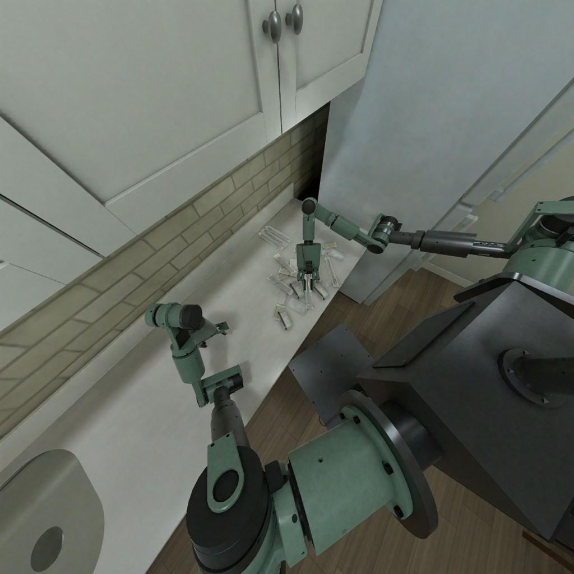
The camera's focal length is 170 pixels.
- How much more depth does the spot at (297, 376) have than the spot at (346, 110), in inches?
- around 18.6 inches
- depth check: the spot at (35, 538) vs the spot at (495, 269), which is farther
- the spot at (495, 269)
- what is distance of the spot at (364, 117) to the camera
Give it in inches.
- around 27.1 inches
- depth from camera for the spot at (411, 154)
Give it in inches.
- around 26.7 inches
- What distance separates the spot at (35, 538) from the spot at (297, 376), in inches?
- around 47.9 inches
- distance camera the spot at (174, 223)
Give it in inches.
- around 25.0 inches
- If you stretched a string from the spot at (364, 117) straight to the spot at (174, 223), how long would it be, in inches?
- around 33.9 inches
